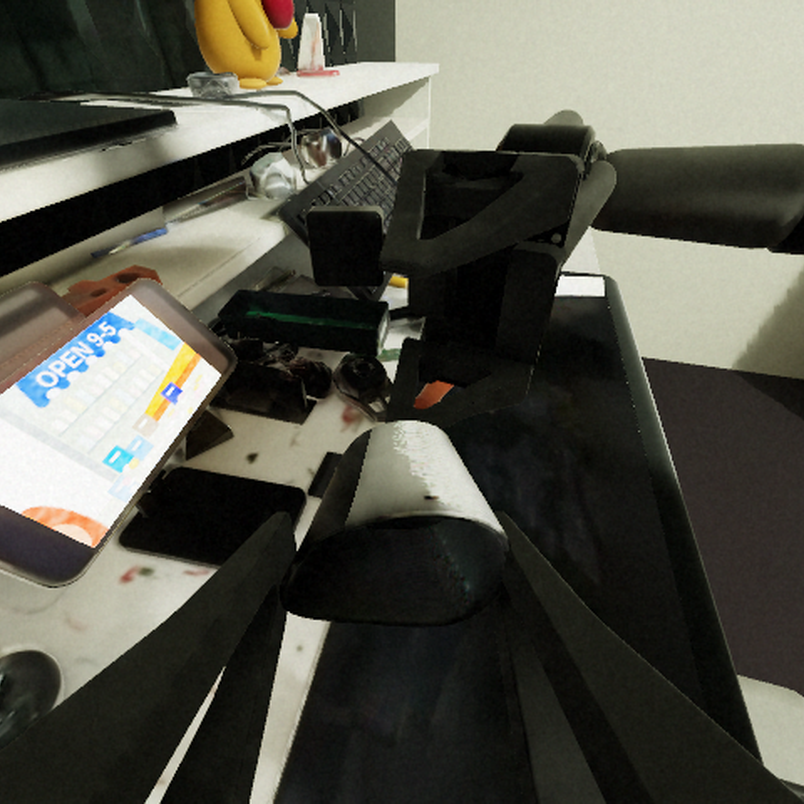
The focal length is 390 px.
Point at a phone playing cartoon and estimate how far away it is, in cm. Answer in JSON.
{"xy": [79, 461], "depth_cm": 18.2}
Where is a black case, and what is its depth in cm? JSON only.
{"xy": [307, 329], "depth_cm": 40.4}
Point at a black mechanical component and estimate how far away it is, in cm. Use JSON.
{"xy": [359, 386], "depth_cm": 35.6}
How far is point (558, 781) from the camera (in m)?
0.066
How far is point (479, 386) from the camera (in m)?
0.170
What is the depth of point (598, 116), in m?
1.173
